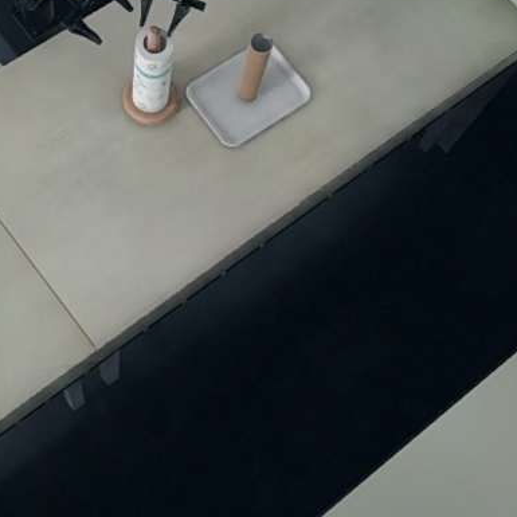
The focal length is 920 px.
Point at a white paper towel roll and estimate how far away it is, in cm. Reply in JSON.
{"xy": [151, 81], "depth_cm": 200.9}
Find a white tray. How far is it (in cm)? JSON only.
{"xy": [218, 104], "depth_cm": 219.8}
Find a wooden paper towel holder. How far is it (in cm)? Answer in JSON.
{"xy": [132, 108], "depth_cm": 215.6}
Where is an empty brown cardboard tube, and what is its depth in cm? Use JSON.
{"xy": [259, 55], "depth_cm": 198.6}
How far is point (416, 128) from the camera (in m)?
2.215
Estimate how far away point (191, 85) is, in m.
2.200
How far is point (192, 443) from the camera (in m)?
2.641
